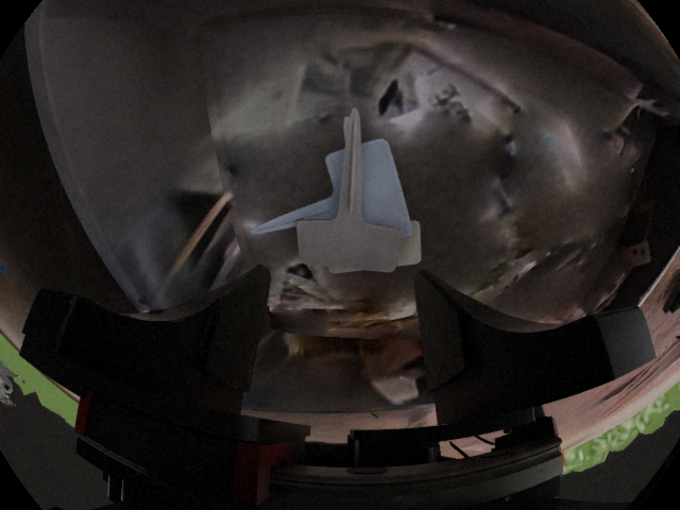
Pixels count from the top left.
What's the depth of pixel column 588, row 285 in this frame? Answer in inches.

Roughly 7.1 inches.

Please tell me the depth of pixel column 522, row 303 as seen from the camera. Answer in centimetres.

Roughly 19.8 centimetres.

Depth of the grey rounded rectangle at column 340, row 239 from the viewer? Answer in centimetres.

Roughly 16.2 centimetres.

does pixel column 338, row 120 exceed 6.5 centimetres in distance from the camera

Yes.

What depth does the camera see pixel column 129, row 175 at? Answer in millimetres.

Roughly 84 millimetres.

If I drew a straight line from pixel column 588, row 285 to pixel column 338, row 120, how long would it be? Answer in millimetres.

Roughly 264 millimetres.

